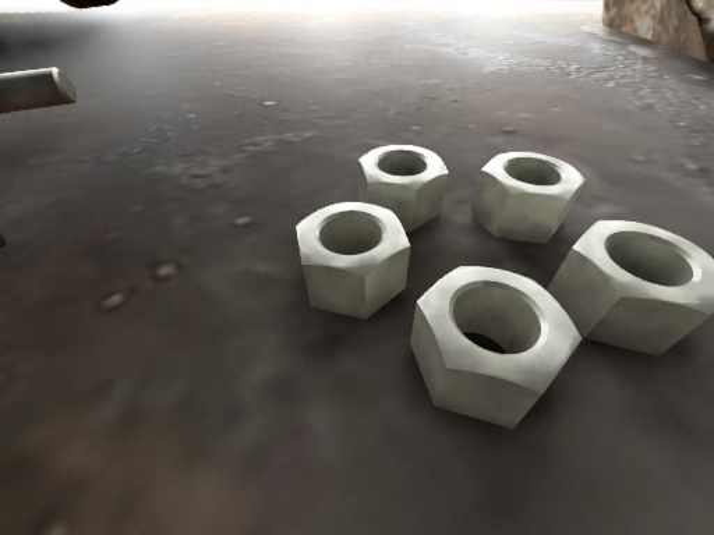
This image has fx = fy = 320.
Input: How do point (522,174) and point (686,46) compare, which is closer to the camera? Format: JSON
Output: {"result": "point (522,174)"}
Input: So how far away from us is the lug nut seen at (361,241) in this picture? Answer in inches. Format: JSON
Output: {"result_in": 3}
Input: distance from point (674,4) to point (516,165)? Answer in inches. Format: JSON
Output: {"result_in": 7}
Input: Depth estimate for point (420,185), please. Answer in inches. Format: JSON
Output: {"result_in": 3}
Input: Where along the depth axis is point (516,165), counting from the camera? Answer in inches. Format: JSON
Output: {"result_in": 3}
